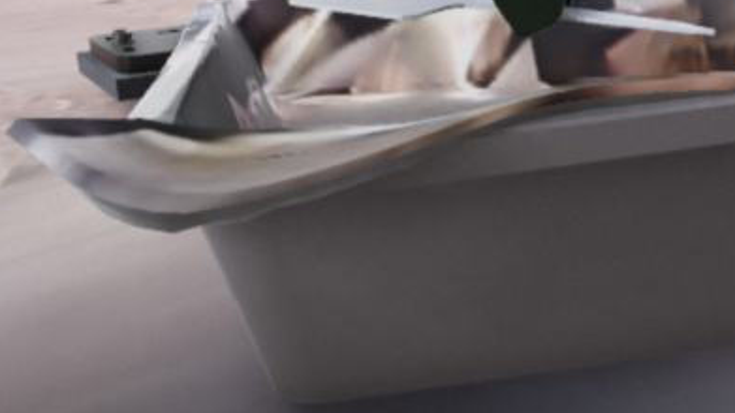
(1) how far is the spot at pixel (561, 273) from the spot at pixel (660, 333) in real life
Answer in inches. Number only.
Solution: 1.4
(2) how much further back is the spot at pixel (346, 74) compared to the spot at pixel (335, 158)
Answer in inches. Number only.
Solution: 10.8
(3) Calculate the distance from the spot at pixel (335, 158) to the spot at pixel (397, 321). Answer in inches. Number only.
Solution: 2.2
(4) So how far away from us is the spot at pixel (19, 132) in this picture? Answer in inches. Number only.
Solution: 5.8
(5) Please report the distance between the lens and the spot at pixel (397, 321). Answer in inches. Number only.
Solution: 7.6
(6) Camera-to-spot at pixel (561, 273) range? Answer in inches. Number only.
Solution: 7.4
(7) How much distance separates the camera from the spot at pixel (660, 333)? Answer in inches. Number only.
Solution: 8.0
